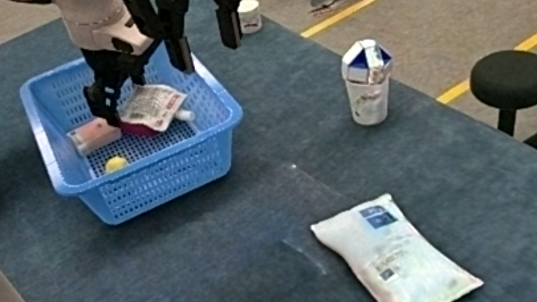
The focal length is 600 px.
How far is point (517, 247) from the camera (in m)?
0.715
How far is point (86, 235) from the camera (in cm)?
84.5
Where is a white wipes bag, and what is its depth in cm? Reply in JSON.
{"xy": [398, 249], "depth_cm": 70.8}
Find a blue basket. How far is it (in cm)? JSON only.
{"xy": [61, 171], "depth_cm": 78.4}
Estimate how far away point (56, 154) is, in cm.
82.2
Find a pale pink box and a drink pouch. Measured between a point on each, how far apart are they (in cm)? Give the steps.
Pale pink box: pixel (78, 138), depth ≈ 97.8 cm
Drink pouch: pixel (135, 115), depth ≈ 97.5 cm
Offset across the image ≈ 10.1 cm
Depth offset = 97.8 − 97.5 = 0.3 cm
Straight-line distance = √(offset across the image² + depth offset²) = √(10.1² + 0.3²) = 10.1 cm
